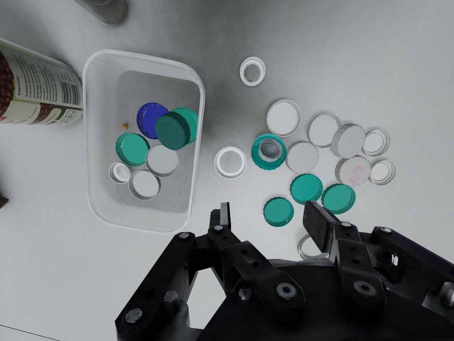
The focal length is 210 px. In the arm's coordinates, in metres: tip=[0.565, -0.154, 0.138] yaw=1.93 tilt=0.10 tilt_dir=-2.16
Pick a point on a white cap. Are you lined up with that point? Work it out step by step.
White cap: pixel (350, 168)
Going straight down, the gripper lands at: (254, 179)
Gap right in the picture ≈ 0.117 m
Gap up in the picture ≈ 0.017 m
Picture right, in the arm's axes = (cos(yaw), sin(yaw)) = (cos(1.93), sin(1.93)) = (-0.352, 0.936)
Picture up, in the arm's axes = (-sin(yaw), cos(yaw)) = (-0.936, -0.352)
Move = gap right · picture right + gap up · picture up = 0.117 · (-0.352, 0.936) + 0.017 · (-0.936, -0.352) = (-0.057, 0.104) m
Goal = tip + move = (0.565, -0.154) + (-0.057, 0.104) = (0.508, -0.050) m
Length of the move = √((-0.057)² + 0.104²) = 0.119 m
Lined up (within 0.02 m)? 0.119 ≥ 0.02, so no
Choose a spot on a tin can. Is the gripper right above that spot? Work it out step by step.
Tin can: pixel (19, 78)
Going straight down, the gripper lands at: (254, 179)
Gap right in the picture ≈ -0.203 m
Gap up in the picture ≈ 0.107 m
Picture right, in the arm's axes = (cos(yaw), sin(yaw)) = (cos(1.93), sin(1.93)) = (-0.352, 0.936)
Picture up, in the arm's axes = (-sin(yaw), cos(yaw)) = (-0.936, -0.352)
Move = gap right · picture right + gap up · picture up = -0.203 · (-0.352, 0.936) + 0.107 · (-0.936, -0.352) = (-0.029, -0.228) m
Goal = tip + move = (0.565, -0.154) + (-0.029, -0.228) = (0.536, -0.382) m
Length of the move = √((-0.029)² + (-0.228)²) = 0.230 m
Lined up (within 0.02 m)? 0.230 ≥ 0.02, so no
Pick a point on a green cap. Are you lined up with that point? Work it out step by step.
Green cap: pixel (345, 201)
Going straight down, the gripper lands at: (254, 179)
Gap right in the picture ≈ 0.122 m
Gap up in the picture ≈ -0.030 m
Picture right, in the arm's axes = (cos(yaw), sin(yaw)) = (cos(1.93), sin(1.93)) = (-0.352, 0.936)
Picture up, in the arm's axes = (-sin(yaw), cos(yaw)) = (-0.936, -0.352)
Move = gap right · picture right + gap up · picture up = 0.122 · (-0.352, 0.936) + (-0.030) · (-0.936, -0.352) = (-0.015, 0.125) m
Goal = tip + move = (0.565, -0.154) + (-0.015, 0.125) = (0.550, -0.029) m
Length of the move = √((-0.015)² + 0.125²) = 0.126 m
Lined up (within 0.02 m)? 0.126 ≥ 0.02, so no
